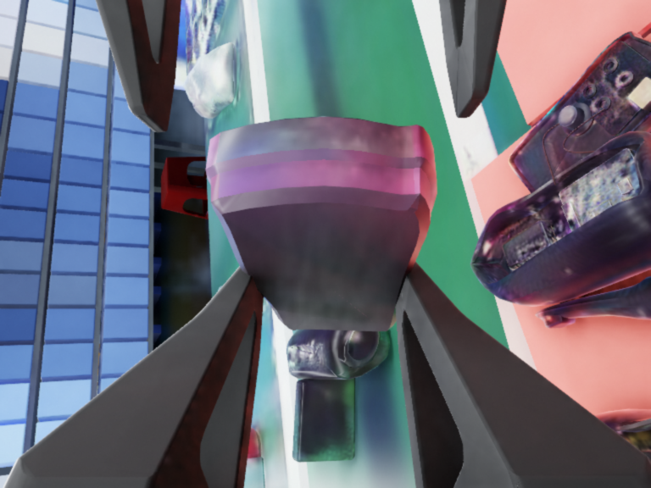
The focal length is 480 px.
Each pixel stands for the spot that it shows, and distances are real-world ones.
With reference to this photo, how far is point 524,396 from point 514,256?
0.201 m

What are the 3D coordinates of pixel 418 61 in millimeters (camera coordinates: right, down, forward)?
(83, -163, 432)

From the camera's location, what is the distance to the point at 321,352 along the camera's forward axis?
1.480 feet

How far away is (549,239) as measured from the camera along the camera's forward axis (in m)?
0.242

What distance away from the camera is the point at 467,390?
74mm

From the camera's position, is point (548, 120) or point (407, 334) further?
point (548, 120)

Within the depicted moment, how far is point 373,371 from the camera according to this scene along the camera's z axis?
1.529 feet

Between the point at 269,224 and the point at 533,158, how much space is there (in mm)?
230

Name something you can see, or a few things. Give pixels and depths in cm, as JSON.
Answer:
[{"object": "dark tapered block", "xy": [317, 235], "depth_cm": 9.5}, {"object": "black housing", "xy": [551, 242], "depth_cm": 24.2}]

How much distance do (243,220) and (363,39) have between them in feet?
1.599

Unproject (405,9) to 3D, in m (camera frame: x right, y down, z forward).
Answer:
(0.075, -0.220, 0.454)

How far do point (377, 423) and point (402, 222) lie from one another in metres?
0.405

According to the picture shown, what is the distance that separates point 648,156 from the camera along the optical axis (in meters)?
0.197

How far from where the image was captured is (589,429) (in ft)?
0.217

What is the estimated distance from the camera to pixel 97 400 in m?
0.072

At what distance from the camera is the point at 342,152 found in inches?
3.32

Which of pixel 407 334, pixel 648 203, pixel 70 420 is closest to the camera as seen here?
pixel 70 420

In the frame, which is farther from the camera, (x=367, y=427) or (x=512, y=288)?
(x=367, y=427)
